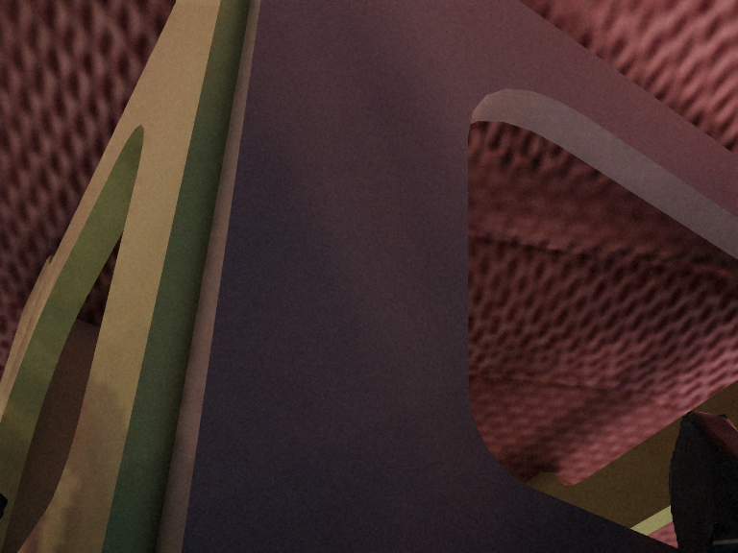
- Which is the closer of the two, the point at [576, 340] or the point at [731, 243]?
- The point at [731, 243].
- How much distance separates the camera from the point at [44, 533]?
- 9.4 cm.
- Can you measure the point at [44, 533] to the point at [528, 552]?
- 6.0 cm.
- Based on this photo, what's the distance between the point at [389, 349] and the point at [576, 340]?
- 21.6 cm.
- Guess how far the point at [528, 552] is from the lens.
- 8.7 cm.
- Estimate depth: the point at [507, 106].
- 15.8 cm.
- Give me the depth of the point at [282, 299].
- 8.7 cm.
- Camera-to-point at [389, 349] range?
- 9.2 cm.
